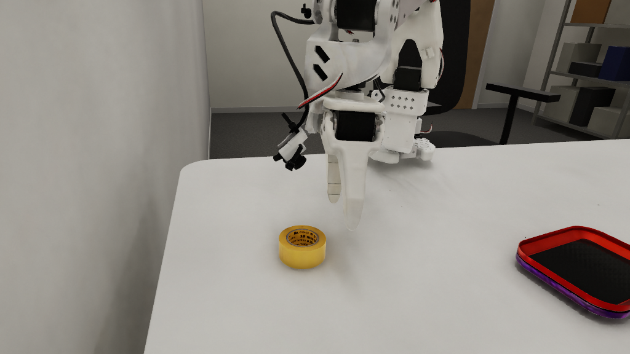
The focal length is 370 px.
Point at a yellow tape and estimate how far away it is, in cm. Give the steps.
Position in the image: (292, 253)
Edges: (278, 247), (325, 247)
Apparent size = 325 − 278 = 47 px
Actual size ≈ 4.0 cm
Distance = focal length × actual size ÷ apparent size = 370 × 4.0 ÷ 47 = 31.5 cm
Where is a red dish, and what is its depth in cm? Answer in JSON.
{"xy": [585, 273], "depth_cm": 30.8}
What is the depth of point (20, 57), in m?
0.20
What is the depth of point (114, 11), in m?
0.39
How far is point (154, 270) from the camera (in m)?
0.51
